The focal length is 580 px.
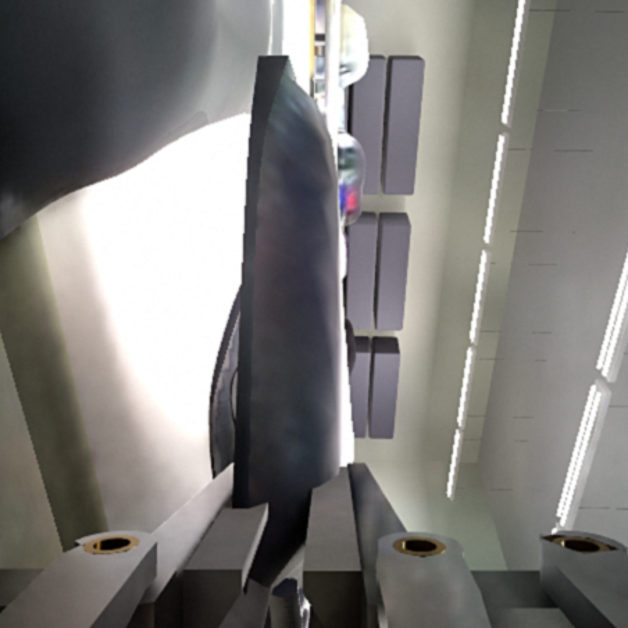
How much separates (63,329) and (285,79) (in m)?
0.098

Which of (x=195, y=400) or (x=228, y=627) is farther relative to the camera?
(x=195, y=400)

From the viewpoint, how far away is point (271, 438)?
0.363ft

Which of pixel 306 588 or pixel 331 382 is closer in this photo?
pixel 306 588

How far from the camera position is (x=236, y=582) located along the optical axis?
7.5cm

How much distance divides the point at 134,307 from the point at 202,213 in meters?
0.121

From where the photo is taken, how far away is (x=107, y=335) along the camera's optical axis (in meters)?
0.204

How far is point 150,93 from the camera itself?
0.201 m

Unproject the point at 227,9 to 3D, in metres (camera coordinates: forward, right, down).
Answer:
(0.286, -0.043, -0.152)

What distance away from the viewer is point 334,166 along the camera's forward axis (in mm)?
169

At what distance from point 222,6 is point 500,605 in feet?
0.928

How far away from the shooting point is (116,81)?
17.5 centimetres

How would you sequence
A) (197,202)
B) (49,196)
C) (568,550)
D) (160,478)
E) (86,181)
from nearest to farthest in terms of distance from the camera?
1. (568,550)
2. (49,196)
3. (86,181)
4. (160,478)
5. (197,202)

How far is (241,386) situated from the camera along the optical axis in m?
0.111

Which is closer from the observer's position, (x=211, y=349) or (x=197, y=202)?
(x=197, y=202)

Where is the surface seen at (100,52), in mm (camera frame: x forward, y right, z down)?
(163, -60, -74)

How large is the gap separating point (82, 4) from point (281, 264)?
90 mm

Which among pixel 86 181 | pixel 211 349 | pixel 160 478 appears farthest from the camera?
pixel 211 349

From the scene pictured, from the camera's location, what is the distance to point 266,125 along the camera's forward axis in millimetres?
147

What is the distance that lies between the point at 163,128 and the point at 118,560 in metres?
0.199

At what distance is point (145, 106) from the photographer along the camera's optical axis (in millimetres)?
200

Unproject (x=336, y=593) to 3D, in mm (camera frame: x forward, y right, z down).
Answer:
(74, 3, 36)

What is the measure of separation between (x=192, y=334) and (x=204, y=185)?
0.292 ft
